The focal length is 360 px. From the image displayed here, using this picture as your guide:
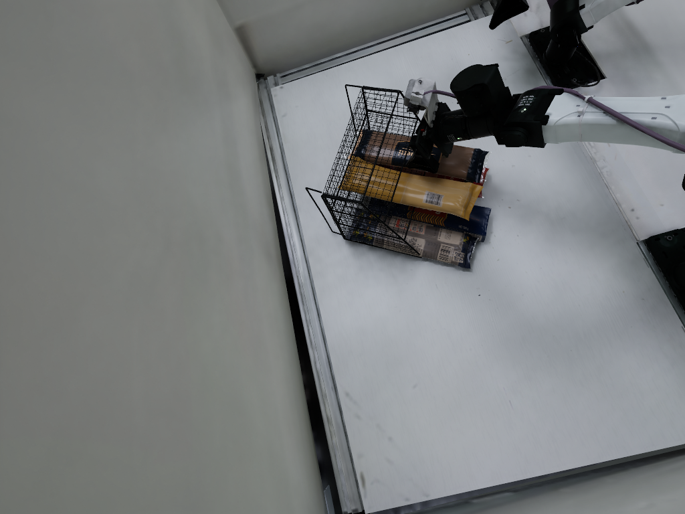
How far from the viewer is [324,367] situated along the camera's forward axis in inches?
32.32

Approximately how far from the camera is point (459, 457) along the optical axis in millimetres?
710

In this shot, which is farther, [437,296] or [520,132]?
[437,296]

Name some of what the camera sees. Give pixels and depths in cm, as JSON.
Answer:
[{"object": "yellow pasta bag", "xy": [413, 195], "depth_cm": 76.6}, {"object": "black wire basket", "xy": [325, 198], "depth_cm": 69.3}]

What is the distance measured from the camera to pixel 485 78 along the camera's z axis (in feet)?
1.82

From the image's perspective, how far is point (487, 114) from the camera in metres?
0.62

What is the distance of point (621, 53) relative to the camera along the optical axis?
2.979 ft

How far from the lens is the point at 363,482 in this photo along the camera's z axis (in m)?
0.72

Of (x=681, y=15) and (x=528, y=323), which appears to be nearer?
(x=528, y=323)

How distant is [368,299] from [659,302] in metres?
0.59

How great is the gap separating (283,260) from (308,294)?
0.14 m

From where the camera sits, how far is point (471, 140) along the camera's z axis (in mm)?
911

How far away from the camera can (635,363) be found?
2.321 feet

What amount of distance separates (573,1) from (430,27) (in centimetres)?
38.2

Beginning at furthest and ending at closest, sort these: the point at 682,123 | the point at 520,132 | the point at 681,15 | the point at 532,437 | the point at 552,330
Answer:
the point at 681,15
the point at 552,330
the point at 532,437
the point at 520,132
the point at 682,123

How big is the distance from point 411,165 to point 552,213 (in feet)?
1.13

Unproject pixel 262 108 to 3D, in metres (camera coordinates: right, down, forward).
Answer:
(-0.240, -0.445, 1.087)

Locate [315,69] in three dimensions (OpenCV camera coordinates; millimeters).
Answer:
(-81, -564, 1087)
